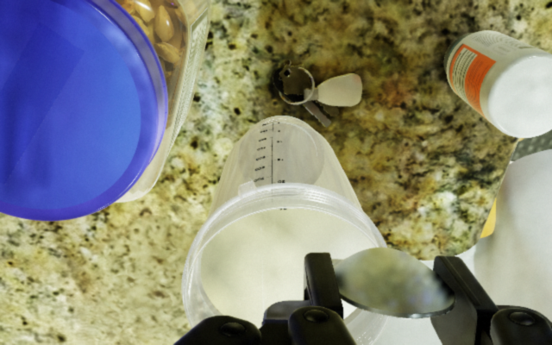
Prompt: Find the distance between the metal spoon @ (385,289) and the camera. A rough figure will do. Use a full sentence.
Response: The estimated depth of the metal spoon @ (385,289) from the camera is 13 cm.

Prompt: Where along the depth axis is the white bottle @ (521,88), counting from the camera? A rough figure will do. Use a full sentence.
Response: Looking through the camera, the white bottle @ (521,88) is about 31 cm away.

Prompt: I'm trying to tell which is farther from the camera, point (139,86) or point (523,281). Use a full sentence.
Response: In this photo, of point (139,86) and point (523,281), the more distant one is point (523,281).

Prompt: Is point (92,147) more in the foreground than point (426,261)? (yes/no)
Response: yes

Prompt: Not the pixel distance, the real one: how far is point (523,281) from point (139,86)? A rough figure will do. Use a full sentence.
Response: Point (523,281) and point (139,86) are 30 cm apart.

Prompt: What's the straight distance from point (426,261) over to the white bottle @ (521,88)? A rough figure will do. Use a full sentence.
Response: The straight-line distance between point (426,261) and the white bottle @ (521,88) is 21 cm.

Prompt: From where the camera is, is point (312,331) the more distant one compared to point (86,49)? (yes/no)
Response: no

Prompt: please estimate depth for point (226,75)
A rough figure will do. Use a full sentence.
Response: The camera is separated from point (226,75) by 41 cm.

